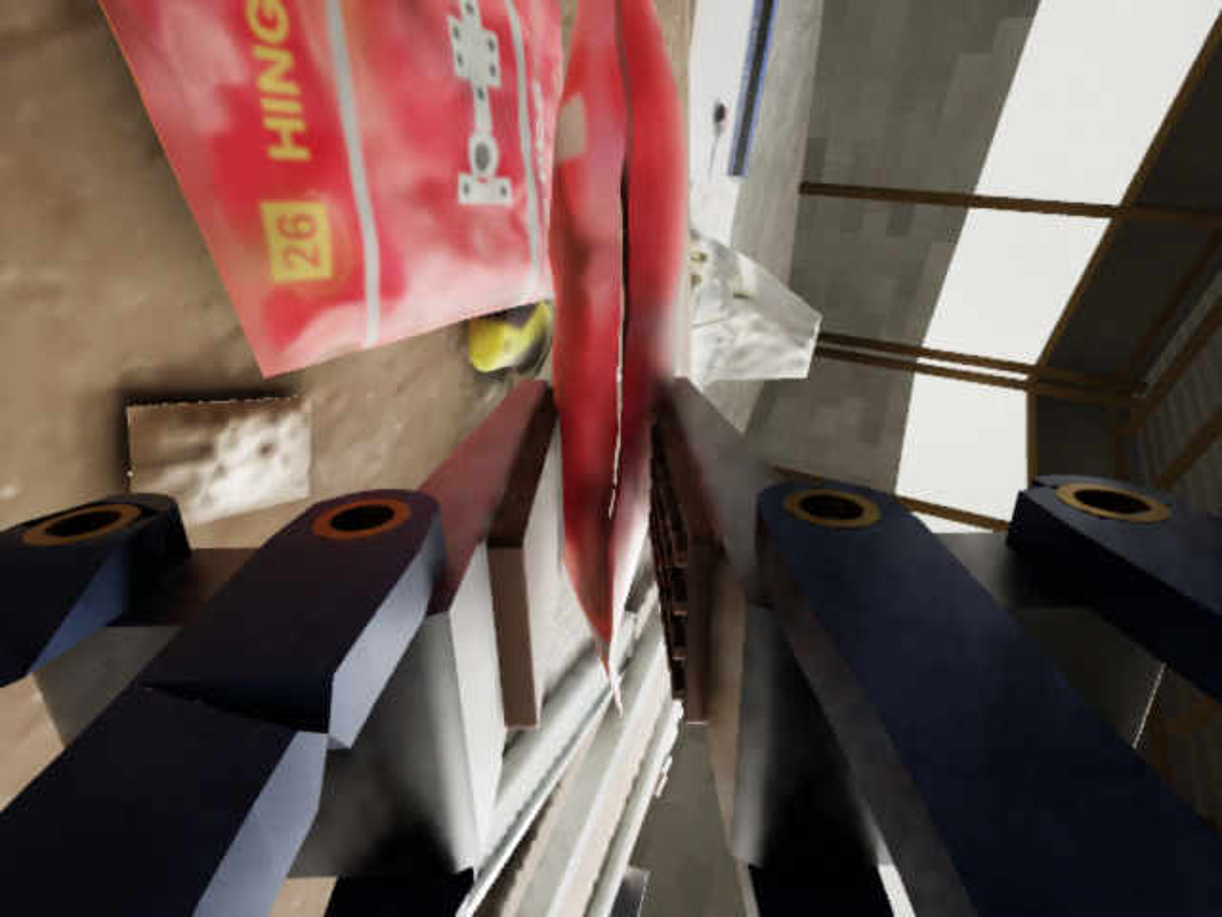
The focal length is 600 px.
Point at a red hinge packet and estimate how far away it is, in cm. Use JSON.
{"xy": [613, 149], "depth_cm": 6.4}
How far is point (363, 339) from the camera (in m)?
0.157
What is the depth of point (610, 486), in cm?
7.9
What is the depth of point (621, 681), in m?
0.524
